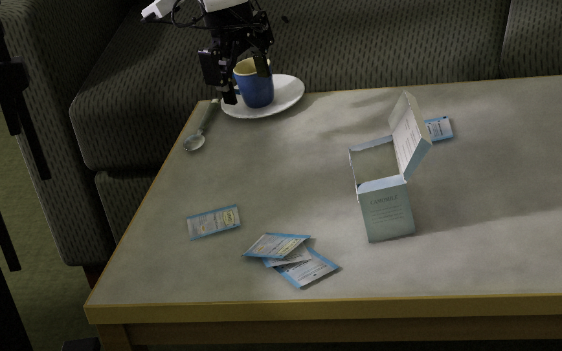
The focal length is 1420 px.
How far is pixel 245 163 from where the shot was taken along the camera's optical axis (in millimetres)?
2202

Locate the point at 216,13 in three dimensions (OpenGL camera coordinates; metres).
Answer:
(-0.095, 0.238, -2.098)

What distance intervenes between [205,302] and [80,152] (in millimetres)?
808

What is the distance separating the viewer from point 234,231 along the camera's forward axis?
6.709 feet

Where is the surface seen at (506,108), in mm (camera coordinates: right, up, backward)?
(343, 101, -2167)

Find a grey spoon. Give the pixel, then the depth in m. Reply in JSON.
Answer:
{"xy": [193, 140], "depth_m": 2.290}

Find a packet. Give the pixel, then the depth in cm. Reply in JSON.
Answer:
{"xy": [219, 223], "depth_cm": 206.4}

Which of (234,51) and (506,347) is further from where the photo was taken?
(506,347)

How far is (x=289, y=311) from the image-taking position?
1882mm

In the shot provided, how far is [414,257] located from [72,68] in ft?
3.171

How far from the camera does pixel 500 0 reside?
254.6cm

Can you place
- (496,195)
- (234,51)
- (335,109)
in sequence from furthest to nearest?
(335,109)
(234,51)
(496,195)

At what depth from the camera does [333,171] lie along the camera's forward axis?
212.4 centimetres

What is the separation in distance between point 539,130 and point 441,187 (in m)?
0.189

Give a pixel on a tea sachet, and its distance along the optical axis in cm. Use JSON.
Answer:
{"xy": [270, 249], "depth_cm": 196.9}

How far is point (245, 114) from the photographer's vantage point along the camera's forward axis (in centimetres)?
231.5

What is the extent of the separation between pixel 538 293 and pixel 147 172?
104.7 cm

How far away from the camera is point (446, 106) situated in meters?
2.214

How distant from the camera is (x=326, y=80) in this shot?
243.1 centimetres

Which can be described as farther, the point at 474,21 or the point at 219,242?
the point at 474,21
